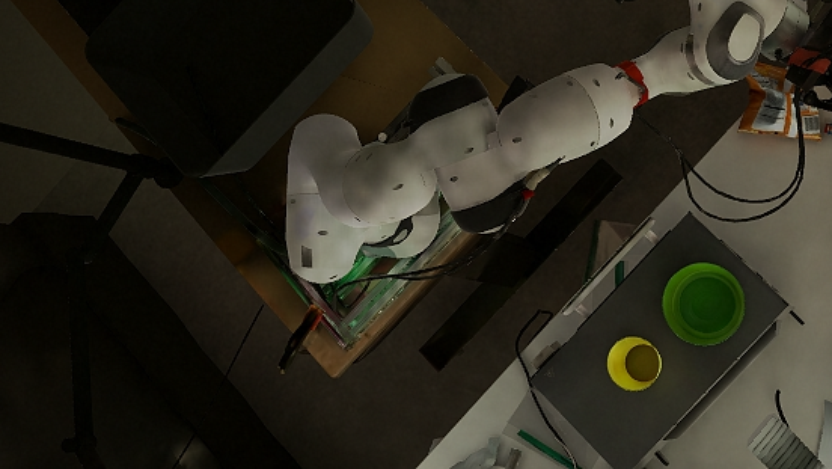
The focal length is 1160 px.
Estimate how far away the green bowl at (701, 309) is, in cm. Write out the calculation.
Physical size ≈ 12.1 cm
Edge pixels: (661, 303), (744, 303)
Size in the image = 744 - 661 = 83 px
Distance from the camera = focal length · physical size / size in the image = 1160 · 12.1 / 83 = 169.1 cm
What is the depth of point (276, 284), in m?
2.197
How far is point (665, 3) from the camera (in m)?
2.813
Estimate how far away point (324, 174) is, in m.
1.645
